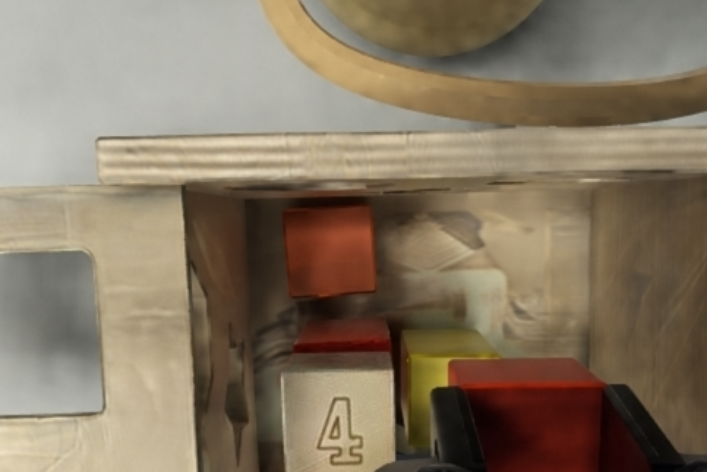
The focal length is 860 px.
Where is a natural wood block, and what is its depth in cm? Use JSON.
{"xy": [354, 397], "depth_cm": 22.4}
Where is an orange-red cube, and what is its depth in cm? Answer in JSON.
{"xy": [315, 242], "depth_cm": 27.4}
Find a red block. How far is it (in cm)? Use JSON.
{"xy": [359, 339], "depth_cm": 25.3}
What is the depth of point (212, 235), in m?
0.237
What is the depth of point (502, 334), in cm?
30.8
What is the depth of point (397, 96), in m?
0.091
